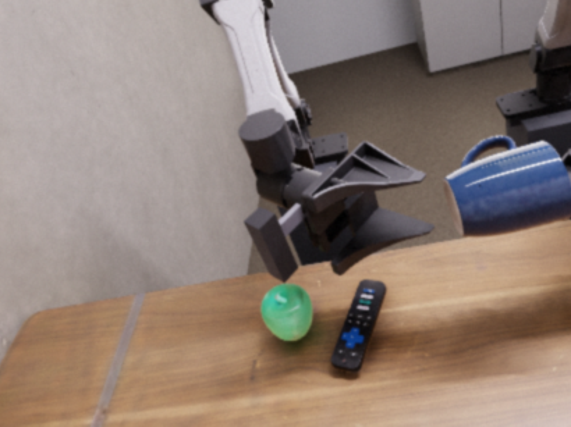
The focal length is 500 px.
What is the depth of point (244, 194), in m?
2.220
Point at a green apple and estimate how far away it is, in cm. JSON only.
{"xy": [280, 305], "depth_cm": 67.0}
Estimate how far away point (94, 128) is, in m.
1.215
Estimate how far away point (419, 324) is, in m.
0.668
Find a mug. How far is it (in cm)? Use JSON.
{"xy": [524, 198], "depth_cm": 47.5}
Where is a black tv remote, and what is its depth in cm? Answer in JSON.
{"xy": [357, 335], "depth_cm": 65.6}
